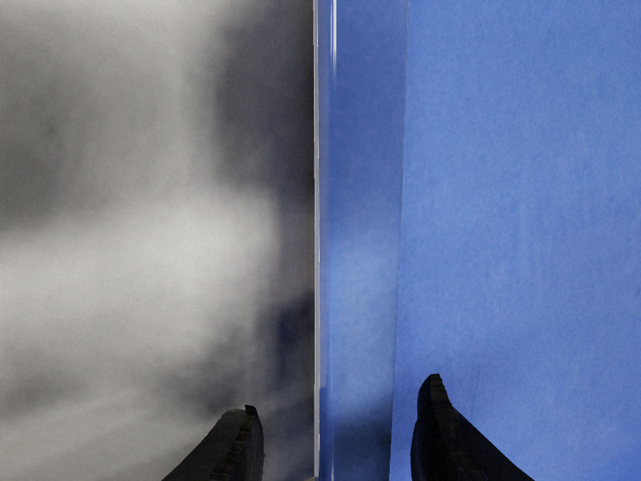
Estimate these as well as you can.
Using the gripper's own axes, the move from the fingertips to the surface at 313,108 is one centimetre left, six centimetres up and two centimetres forward.
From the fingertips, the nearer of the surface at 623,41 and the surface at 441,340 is the surface at 441,340.
